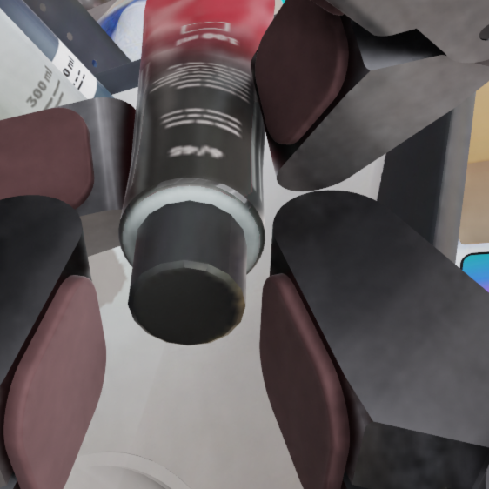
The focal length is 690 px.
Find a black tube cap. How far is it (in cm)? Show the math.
Pixel: (177, 305)
Opposite edges: (181, 344), (199, 201)
Size in the image = sqrt((199 - 181)^2 + (344 - 201)^2) = 144 px
True size: about 2.7 cm
Distance = focal length * true size / size in the image = 690 * 2.7 / 144 = 12.9 cm
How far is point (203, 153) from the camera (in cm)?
13.9
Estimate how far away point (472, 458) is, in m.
0.083
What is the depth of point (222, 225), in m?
0.130
